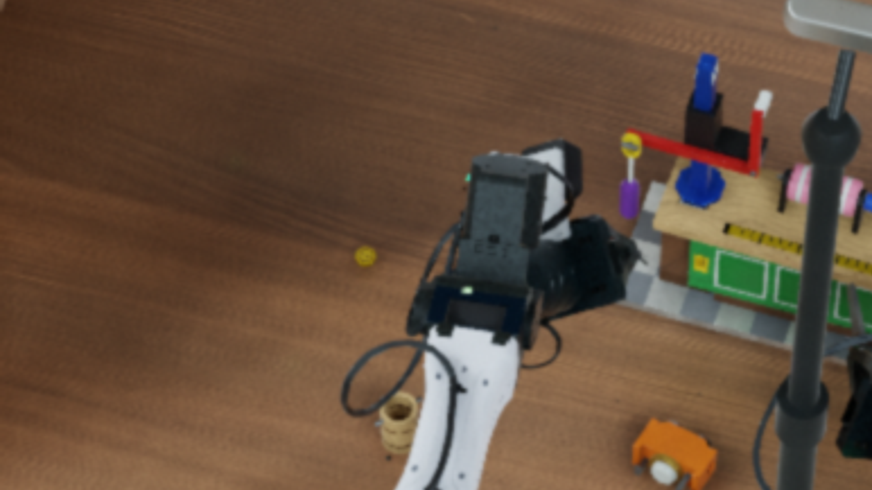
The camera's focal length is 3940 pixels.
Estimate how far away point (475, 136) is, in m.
3.341
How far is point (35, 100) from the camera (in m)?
3.345
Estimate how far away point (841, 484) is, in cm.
316.5
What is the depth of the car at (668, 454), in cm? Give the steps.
True size ≈ 6.5 cm
Opposite edges: (638, 438), (709, 477)
Size in pixels = sqrt((709 - 638)^2 + (477 - 438)^2) = 81 px
Depth = focal length * true size / size in pixels = 3940 * 6.5 / 81 = 316.2 cm
